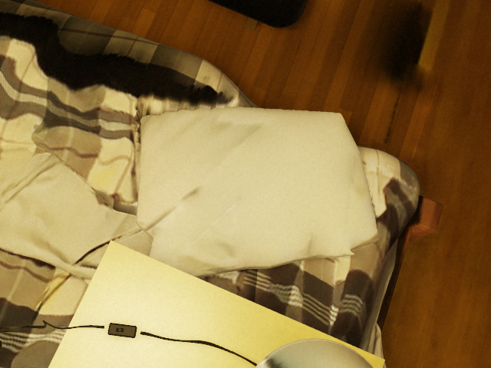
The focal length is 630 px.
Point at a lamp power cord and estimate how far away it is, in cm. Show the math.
Location: (113, 331)
Edge pixels: (108, 328), (136, 332)
Apparent size = sqrt((136 - 108)^2 + (332 - 328)^2) = 28 px
Real size ≈ 4.9 cm
Depth = focal length * real size / apparent size = 630 * 4.9 / 28 = 110.2 cm
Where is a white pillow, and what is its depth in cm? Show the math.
Location: (263, 177)
Edge pixels: (137, 200), (365, 171)
Apparent size = sqrt((365 - 137)^2 + (200 - 171)^2) = 230 px
Real size ≈ 57.5 cm
Depth = focal length * real size / apparent size = 630 * 57.5 / 230 = 157.5 cm
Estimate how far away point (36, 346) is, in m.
1.483
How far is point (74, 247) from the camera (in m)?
1.527
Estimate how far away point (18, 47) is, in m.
1.619
